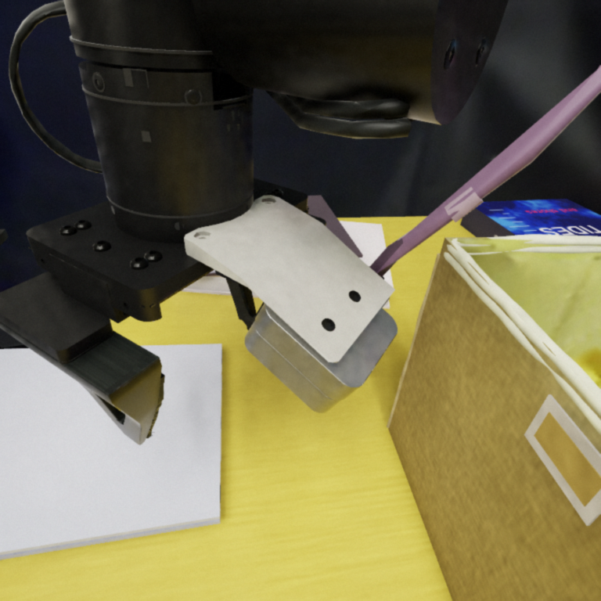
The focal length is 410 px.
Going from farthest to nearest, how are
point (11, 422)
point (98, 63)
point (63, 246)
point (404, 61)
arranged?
point (11, 422) > point (63, 246) > point (98, 63) > point (404, 61)

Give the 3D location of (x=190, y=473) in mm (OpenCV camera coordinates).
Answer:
(-74, 116, 272)

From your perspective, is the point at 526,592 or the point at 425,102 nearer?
the point at 425,102

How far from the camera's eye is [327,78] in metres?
0.09

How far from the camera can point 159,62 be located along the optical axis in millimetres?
115

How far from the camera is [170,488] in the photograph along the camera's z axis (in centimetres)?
26.2

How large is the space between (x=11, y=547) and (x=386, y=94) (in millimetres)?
295

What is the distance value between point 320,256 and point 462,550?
18.1cm

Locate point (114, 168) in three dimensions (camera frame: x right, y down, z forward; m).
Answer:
(-0.063, -0.045, 0.137)

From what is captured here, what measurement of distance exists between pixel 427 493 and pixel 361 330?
6.77 inches

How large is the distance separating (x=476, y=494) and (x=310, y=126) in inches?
7.52

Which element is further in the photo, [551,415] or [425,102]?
[551,415]

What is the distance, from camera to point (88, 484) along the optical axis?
0.26 metres

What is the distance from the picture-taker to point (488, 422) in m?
0.19

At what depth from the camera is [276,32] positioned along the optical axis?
87 mm

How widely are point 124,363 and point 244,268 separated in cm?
5.1

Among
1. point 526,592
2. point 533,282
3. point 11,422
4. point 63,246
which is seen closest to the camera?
point 63,246

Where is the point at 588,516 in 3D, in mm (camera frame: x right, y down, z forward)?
(96, 72, 135)

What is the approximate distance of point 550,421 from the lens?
0.492ft

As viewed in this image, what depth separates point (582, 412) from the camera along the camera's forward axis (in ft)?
0.45

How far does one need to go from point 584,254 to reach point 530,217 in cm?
41.5

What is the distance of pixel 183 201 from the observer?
140 mm
